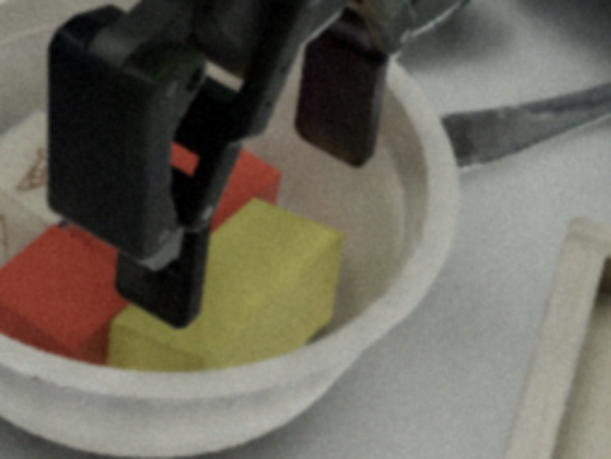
What's the z-distance of the point at [443, 13] from the camera?
1) 94 centimetres
2) 167 centimetres
1

Let me check the distance from the point at [42, 457] to the metal utensil near [489, 136].
1) 8 centimetres
2) 17 centimetres
2

Estimate the distance that separates the point at [339, 455] and the point at [307, 95].
1) 4 centimetres
2) 6 centimetres
3) 9 centimetres
4) 3 centimetres
3

The metal utensil near [489, 136] — depth?
1) 54 centimetres
2) 93 centimetres
3) 18 centimetres
4) 31 centimetres
2

